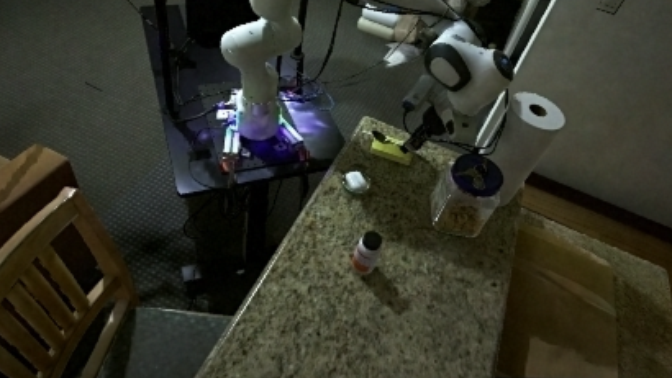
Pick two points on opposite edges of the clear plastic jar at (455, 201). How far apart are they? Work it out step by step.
Actual size ≈ 14.0 cm
Edges: (435, 188), (486, 221)
Size in the image = √((486 − 435)² + (221 − 188)²) = 61 px
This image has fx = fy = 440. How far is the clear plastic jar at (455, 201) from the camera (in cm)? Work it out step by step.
Distance from the camera = focal length × actual size / size in the image = 440 × 14.0 / 61 = 101.0 cm
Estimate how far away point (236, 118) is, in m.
1.425
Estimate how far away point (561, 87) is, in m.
2.234
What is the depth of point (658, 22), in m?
1.891
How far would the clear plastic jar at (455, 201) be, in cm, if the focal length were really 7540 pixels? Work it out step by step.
Distance from the camera = focal length × actual size / size in the image = 7540 × 14.0 / 61 = 1730.5 cm
